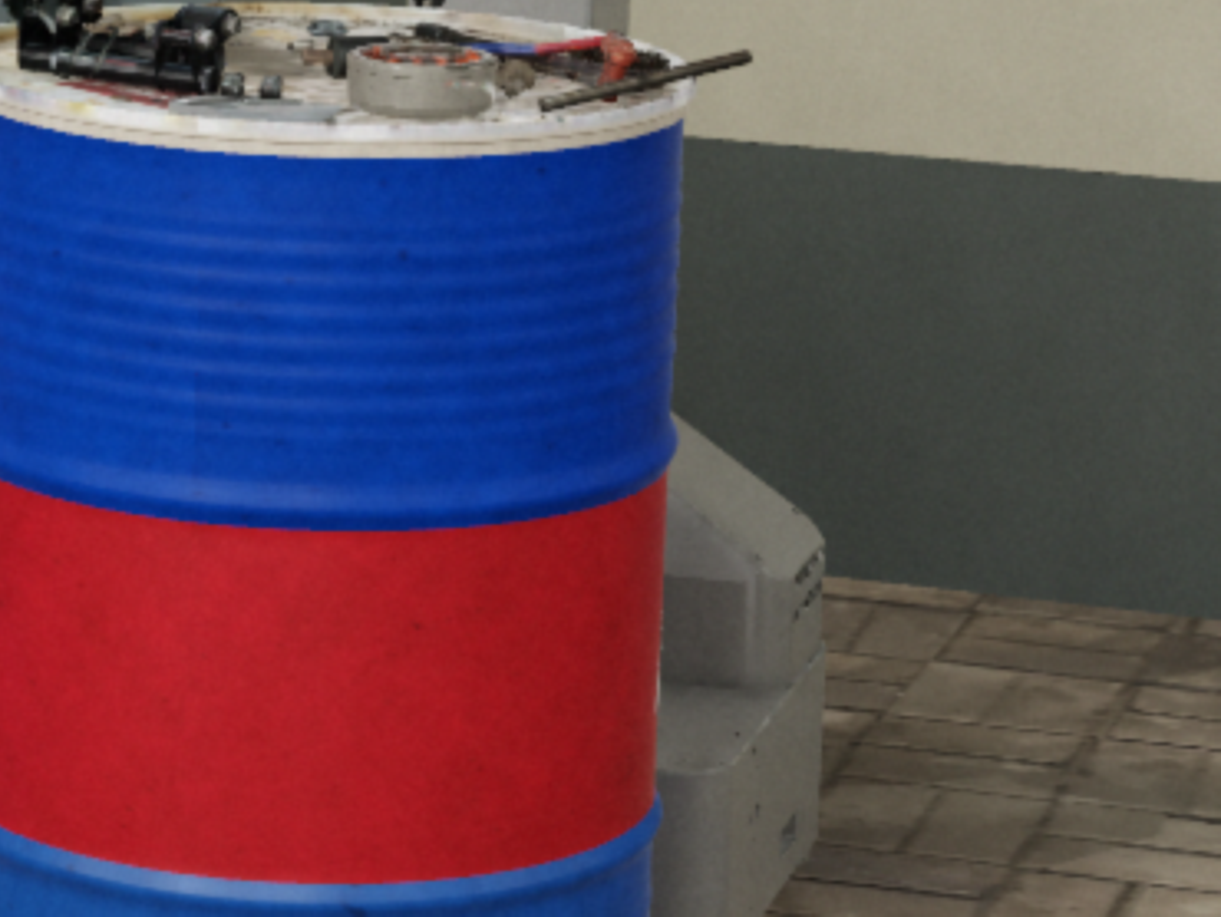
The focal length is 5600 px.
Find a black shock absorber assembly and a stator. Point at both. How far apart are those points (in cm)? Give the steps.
Black shock absorber assembly: at (51, 31), depth ≈ 441.3 cm
Stator: at (457, 90), depth ≈ 428.8 cm
Difference in the image plane ≈ 31.7 cm
Depth difference = 441.3 − 428.8 = 12.5 cm
Distance = √(difference in the image plane² + depth difference²) = √(31.7² + 12.5²) = 34.1 cm
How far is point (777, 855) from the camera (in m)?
5.064
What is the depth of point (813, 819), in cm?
522.4
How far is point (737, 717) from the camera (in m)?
4.980
